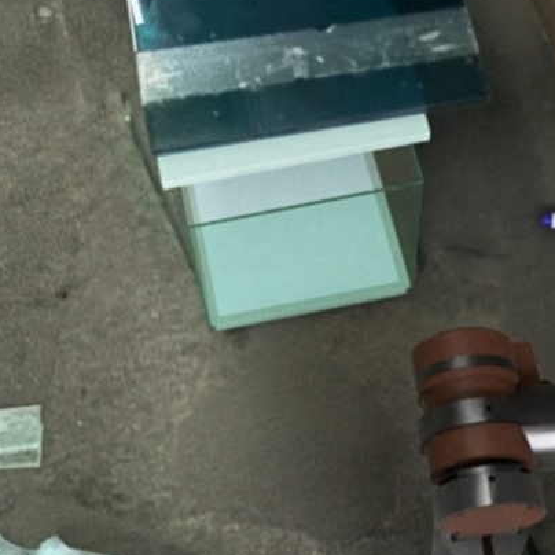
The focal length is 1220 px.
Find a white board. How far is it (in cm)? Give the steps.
Pixel: (326, 144)
Edge pixels: (159, 173), (428, 128)
Size in the image = √((428 − 159)² + (173 − 128)²) = 273 px
Real size ≈ 20.0 cm
Depth = focal length × real size ÷ size in the image = 1220 × 20.0 ÷ 273 = 89.4 cm
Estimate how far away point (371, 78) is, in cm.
91.2
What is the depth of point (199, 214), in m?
1.084
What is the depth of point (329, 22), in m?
0.943
